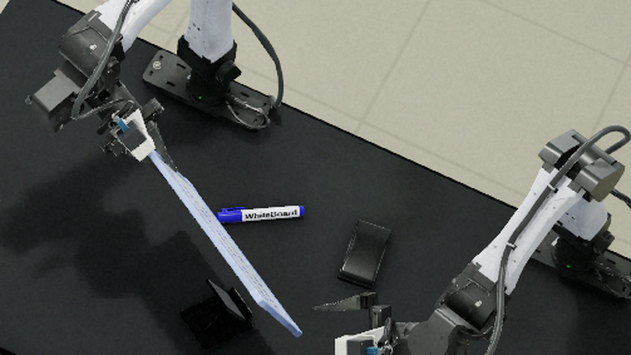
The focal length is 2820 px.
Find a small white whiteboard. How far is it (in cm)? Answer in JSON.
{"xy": [220, 232], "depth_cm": 402.7}
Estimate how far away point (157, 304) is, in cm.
414.8
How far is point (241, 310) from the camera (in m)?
4.150
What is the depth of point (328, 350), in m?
4.140
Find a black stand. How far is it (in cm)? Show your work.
Location: (217, 314)
Endpoints: (190, 330), (240, 296)
Apparent span = √((240 - 190)² + (330 - 296)²) = 60 px
Physical span ≈ 9.4 cm
Distance from the camera = focal length · physical span / apparent span = 2820 · 9.4 / 60 = 441.8 cm
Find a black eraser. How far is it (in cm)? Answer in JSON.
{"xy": [363, 247], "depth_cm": 422.8}
